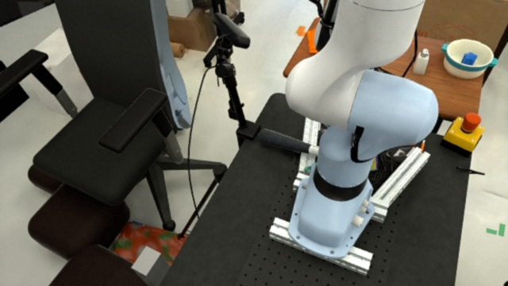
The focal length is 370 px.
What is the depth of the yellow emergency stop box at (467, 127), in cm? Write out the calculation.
True span ≈ 11.6 cm
Endpoints: (453, 151), (476, 114)
Span in pixels = √((476 - 453)² + (151 - 114)²) = 44 px
Distance = focal length · true span / span in pixels = 370 · 11.6 / 44 = 97.5 cm
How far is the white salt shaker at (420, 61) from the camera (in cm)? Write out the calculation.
True span ≈ 8.2 cm
Endpoints: (417, 73), (425, 49)
Span in pixels = √((425 - 417)² + (73 - 49)²) = 25 px
Distance = focal length · true span / span in pixels = 370 · 8.2 / 25 = 121.4 cm
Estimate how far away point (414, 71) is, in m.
1.197
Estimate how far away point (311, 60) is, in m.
0.616
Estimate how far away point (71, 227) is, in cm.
152.9
